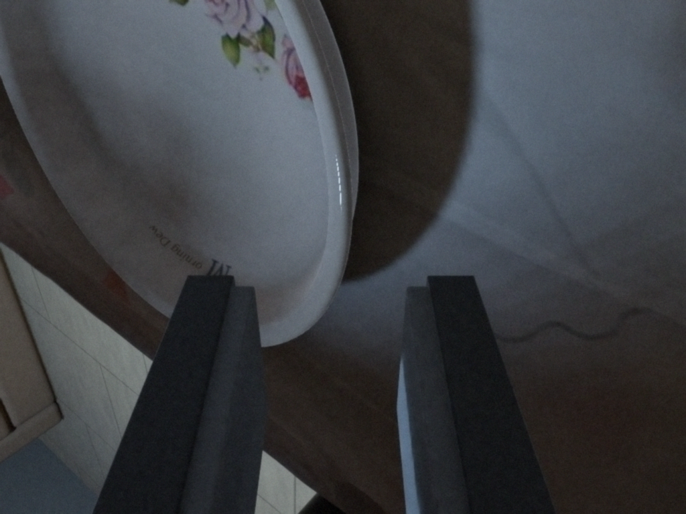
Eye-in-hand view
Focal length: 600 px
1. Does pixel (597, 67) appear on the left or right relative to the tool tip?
right
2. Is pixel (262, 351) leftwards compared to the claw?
yes
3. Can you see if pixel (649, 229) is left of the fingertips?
no
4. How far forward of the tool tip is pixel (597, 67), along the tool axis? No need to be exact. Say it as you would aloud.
two inches
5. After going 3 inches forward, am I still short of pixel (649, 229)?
no
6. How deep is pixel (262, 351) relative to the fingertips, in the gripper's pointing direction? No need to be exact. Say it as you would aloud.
four inches
